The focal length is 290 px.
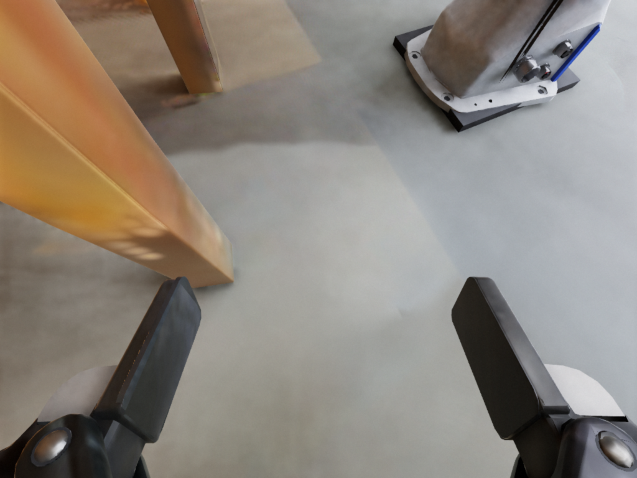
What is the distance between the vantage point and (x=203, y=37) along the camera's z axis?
0.303 m

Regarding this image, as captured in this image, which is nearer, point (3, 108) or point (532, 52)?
point (3, 108)

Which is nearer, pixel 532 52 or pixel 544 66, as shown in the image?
pixel 532 52

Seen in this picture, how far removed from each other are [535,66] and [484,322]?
1.278 ft

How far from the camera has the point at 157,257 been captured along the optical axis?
186 millimetres

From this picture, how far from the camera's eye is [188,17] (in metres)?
0.283

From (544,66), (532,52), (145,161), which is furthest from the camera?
(544,66)

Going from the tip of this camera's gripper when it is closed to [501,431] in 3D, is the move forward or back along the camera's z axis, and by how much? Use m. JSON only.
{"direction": "back", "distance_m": 0.033}

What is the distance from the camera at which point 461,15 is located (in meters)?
0.337

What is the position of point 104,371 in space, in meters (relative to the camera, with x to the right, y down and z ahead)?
(-0.050, 0.031, 0.068)

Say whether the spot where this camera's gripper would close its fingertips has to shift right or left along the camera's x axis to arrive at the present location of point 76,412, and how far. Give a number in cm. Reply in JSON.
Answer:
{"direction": "left", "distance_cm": 5.4}

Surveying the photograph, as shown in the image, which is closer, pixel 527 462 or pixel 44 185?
pixel 527 462

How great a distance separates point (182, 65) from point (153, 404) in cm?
37.1

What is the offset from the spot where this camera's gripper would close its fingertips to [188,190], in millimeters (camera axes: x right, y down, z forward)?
(-87, -41, 82)

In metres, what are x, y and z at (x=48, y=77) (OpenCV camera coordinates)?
(-0.074, -0.044, 0.079)

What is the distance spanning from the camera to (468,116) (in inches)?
14.43

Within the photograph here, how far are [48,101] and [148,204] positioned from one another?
0.180 ft

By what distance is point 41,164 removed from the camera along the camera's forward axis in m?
0.089

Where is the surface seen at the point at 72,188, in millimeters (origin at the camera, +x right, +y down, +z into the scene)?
(-88, -18, 103)

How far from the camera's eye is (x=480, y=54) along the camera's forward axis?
330mm

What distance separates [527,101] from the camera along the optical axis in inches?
14.90

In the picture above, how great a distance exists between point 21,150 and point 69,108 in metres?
0.018

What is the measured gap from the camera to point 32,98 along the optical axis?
72 mm

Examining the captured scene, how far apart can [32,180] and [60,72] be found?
0.037 meters

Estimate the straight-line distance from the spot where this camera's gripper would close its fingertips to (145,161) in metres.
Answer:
0.097

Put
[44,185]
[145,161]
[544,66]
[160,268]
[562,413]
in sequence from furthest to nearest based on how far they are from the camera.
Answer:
[544,66] > [160,268] > [145,161] > [44,185] > [562,413]

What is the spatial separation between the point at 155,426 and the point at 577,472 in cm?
8.7
